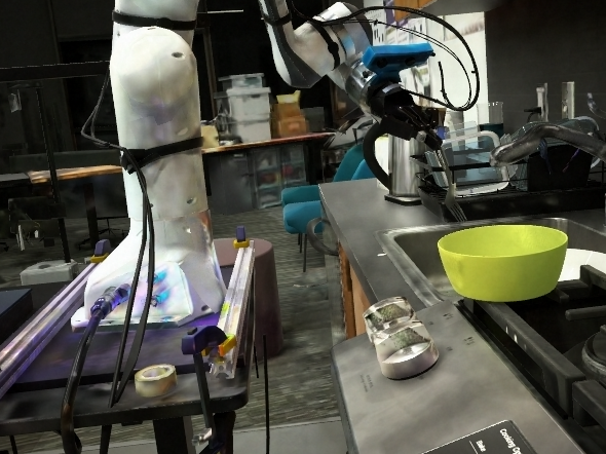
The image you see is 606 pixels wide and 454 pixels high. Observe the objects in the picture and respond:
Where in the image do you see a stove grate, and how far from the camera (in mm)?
(565, 290), 685 mm

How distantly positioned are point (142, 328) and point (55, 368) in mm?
125

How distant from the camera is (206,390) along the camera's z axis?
700 mm

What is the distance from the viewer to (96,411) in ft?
2.306

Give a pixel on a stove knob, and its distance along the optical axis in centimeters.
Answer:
(405,347), 58.2 centimeters

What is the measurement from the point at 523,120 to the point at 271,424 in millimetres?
1351

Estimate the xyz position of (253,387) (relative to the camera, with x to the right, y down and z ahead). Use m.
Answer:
(-0.203, 0.656, 2.794)

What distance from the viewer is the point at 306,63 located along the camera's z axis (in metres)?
1.216

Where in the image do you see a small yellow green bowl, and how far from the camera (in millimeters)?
[477, 251], 700 millimeters

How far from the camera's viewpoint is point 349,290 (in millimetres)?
1679

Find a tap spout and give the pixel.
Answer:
(552,130)

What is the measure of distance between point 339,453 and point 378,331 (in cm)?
169.5

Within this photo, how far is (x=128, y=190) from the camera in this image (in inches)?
36.70

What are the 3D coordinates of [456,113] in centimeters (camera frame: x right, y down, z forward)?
(47.1, -34.8, 209.0)

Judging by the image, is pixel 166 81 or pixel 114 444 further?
pixel 114 444

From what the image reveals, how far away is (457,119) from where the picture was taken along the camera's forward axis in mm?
2095

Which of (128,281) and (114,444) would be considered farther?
(114,444)

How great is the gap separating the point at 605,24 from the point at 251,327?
1.071 meters

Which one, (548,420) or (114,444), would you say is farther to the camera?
(114,444)

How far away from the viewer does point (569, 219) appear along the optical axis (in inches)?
54.39

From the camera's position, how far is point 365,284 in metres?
1.141
